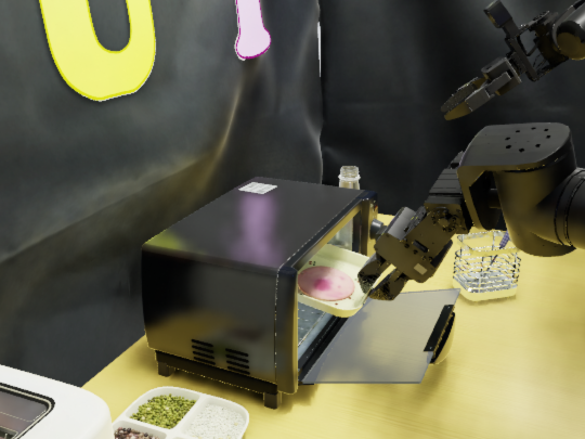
[INFO] depth order the point at x=518, y=151 vs the point at x=374, y=426 - farther: the point at x=374, y=426
[INFO] depth order the black electric oven at pixel x=238, y=311 vs the silver wire utensil basket at pixel x=498, y=285 - farther: the silver wire utensil basket
[INFO] depth order the white divided tray at pixel x=170, y=437 vs the pink round ham slice at pixel x=314, y=276 - farther: the pink round ham slice
[INFO] depth order the point at x=265, y=133 vs the point at x=334, y=116 - farther: the point at x=334, y=116
[INFO] depth order the point at x=388, y=283 vs the point at x=574, y=129 - farther: the point at x=574, y=129
[INFO] sensor-to-point at x=559, y=102 distance: 65.8 inches
